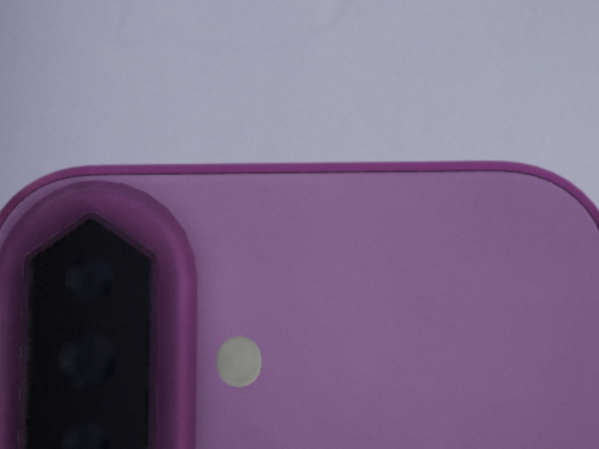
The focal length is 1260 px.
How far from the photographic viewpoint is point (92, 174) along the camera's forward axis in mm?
142

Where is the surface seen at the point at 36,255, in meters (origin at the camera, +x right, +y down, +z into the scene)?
(-0.029, 0.003, 0.137)

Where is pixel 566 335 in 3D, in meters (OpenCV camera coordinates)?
(0.029, 0.012, 0.138)

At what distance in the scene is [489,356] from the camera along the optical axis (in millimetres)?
138

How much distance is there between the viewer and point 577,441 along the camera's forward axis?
13.7 cm

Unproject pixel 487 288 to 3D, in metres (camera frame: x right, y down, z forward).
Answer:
(0.021, 0.007, 0.139)

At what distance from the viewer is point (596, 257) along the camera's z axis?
13.9cm

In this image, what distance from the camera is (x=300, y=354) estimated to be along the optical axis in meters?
0.138

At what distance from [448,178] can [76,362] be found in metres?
0.046

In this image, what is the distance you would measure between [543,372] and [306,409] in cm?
2.6

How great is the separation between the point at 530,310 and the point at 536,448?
15 mm

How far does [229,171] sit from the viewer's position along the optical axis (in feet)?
0.464

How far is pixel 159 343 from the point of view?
0.137 meters

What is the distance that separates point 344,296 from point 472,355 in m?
0.015

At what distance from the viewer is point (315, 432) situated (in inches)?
5.40

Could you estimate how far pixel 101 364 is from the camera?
135 mm
